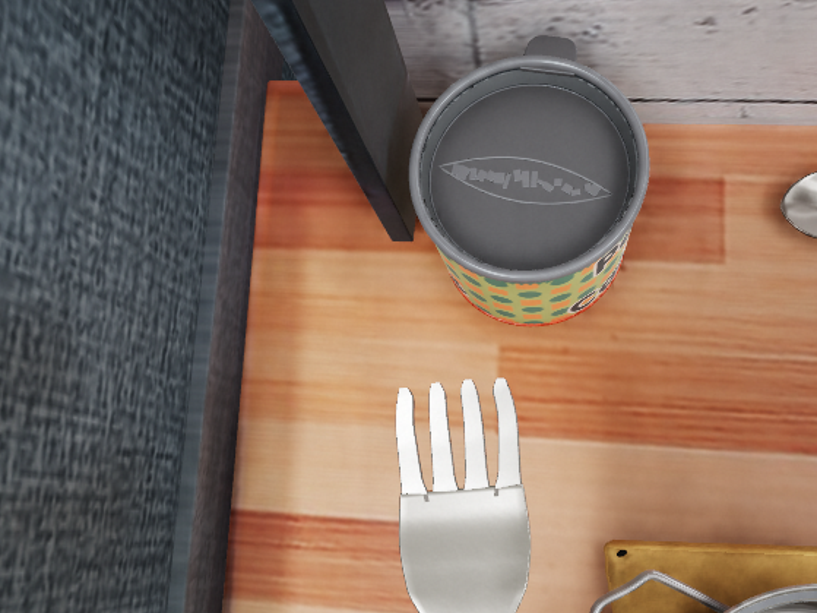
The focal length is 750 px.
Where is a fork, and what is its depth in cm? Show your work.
Position in the image: (485, 523)
Edge pixels: (413, 605), (521, 601)
Apparent size = √((521 − 413)² + (605 − 601)²) = 108 px
Real size ≈ 2.2 cm
Depth = focal length × real size / apparent size = 750 × 2.2 / 108 = 15.3 cm
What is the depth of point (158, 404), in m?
0.234
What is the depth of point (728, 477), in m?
0.249
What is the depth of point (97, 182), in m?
0.200
